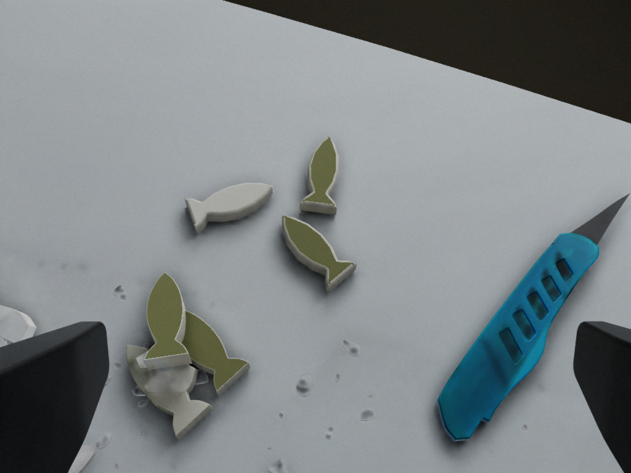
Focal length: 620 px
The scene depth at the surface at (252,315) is 37.5cm.
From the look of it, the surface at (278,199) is 41.2cm from the camera.
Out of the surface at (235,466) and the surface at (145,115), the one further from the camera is the surface at (145,115).
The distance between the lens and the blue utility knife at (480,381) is 35.0cm.
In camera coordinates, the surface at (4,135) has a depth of 42.9cm.
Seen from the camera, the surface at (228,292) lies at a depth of 38.1cm.
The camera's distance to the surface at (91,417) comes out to 10.7cm.
